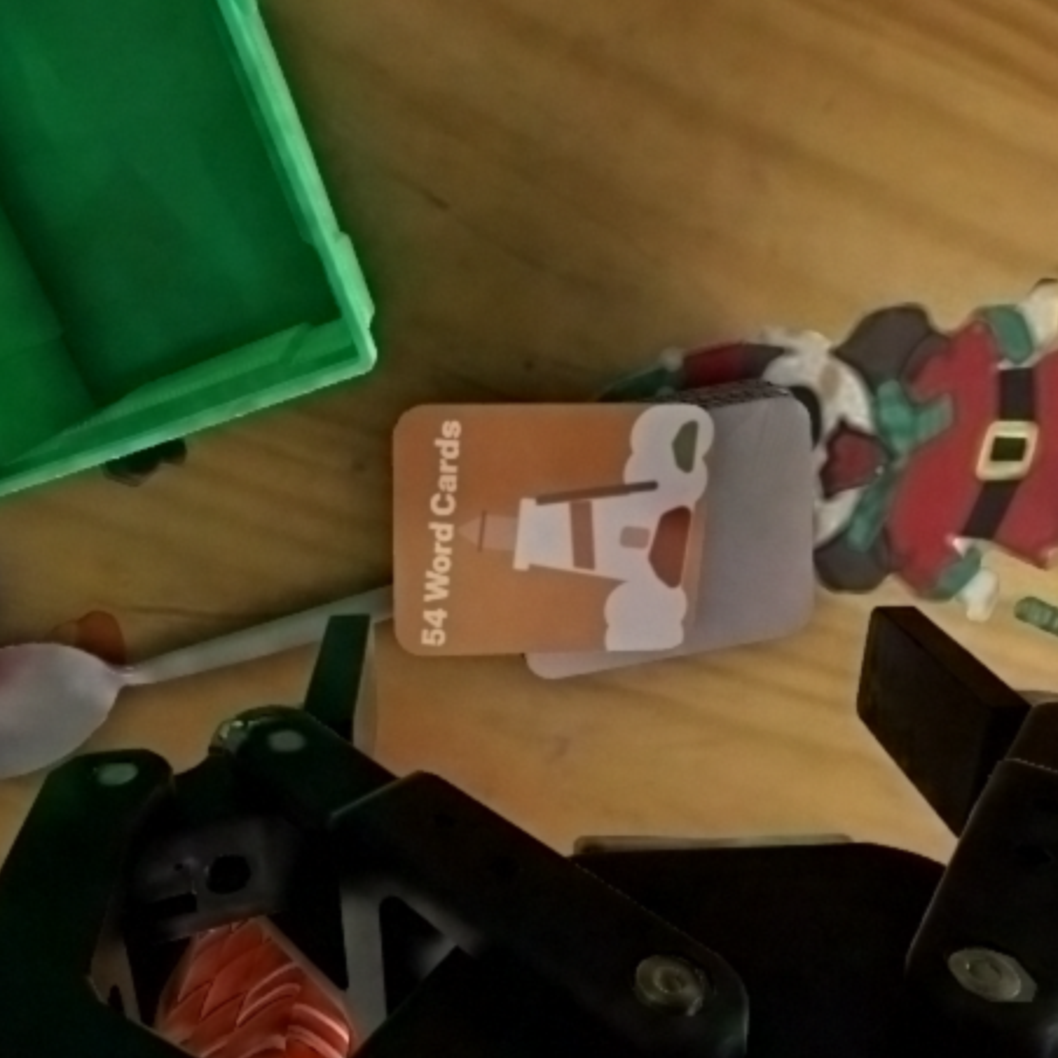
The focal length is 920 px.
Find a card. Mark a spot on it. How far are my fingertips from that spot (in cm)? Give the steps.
Where the fingertips would meet: pixel (609, 631), depth ≈ 17.1 cm
Card: pixel (595, 481), depth ≈ 20.2 cm
Forward = object depth - fingertip depth = 20.2 - 17.1 = 3.1 cm
Right of the fingertips ≈ 0.1 cm
Down from the fingertips ≈ -3.2 cm
Distance = sqrt(forward^2 + right^2 + down^2) = sqrt(3.1^2 + 0.1^2 + (-3.2)^2) = 4.5 cm
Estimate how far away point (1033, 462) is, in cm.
23.4
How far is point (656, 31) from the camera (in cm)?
19.5
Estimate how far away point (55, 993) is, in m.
0.075
